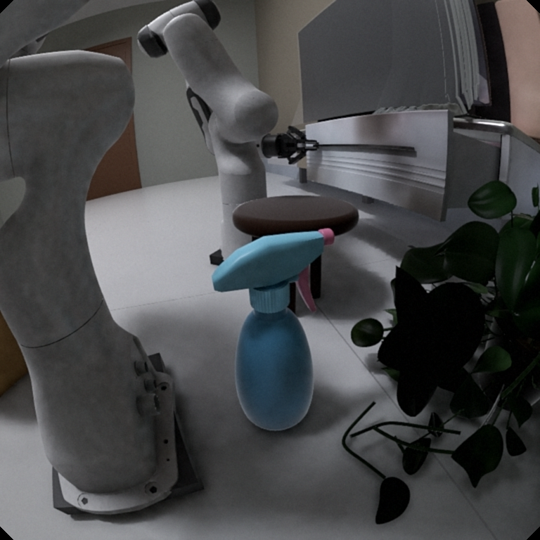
1. Could you work out the distance between the cabinet drawer at 377,151 and the surface at 508,347? (Unit: inches) A rough figure will do. Answer in a sentence.
They're about 17 inches apart.
2. Compare the depth of the blue spray bottle at 261,349 and the cabinet drawer at 377,151. Which is farther? Answer in a sentence.
I'd go with the cabinet drawer.
3. From where this photo was taken, how far away is the surface at 364,355? (Unit: inches) A rough figure will do. Tell me briefly.
About 14 inches.
4. How far does the surface at 508,347 lie from the point of view of this shot? (Unit: inches) A rough figure will do. Tell me briefly.
8 inches or so.
5. Given the surface at 439,442 and the surface at 141,42, return the one closer to the camera. Answer in a sentence.
The surface at 439,442 is nearer the lens.
